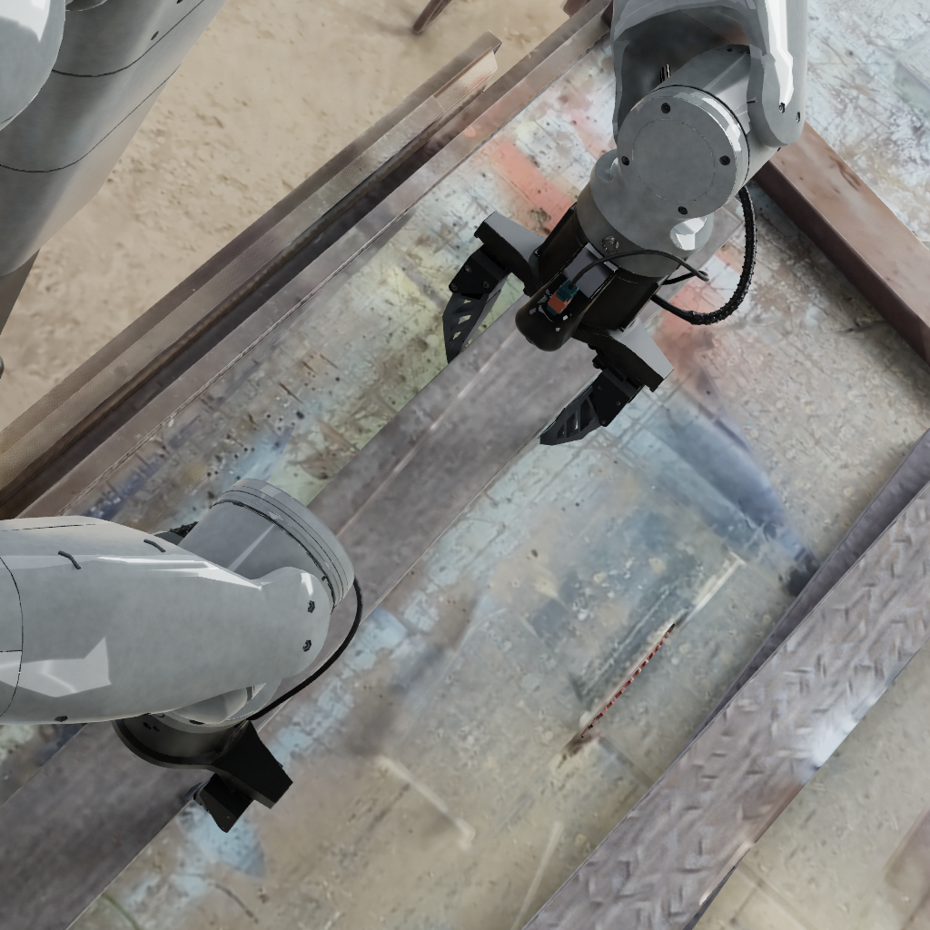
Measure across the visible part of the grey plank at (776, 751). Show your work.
Real span ≈ 7.1 cm
Opposite edges: (725, 705), (809, 781)
Apparent span = √((809 - 725)² + (781 - 705)²) = 113 px
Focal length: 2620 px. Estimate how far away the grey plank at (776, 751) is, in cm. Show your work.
Depth = focal length · real span / apparent span = 2620 · 7.1 / 113 = 164.6 cm
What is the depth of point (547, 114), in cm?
190.4
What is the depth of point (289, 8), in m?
2.823
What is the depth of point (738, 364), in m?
1.858
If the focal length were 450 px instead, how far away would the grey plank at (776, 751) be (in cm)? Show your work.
Depth = focal length · real span / apparent span = 450 · 7.1 / 113 = 28.3 cm
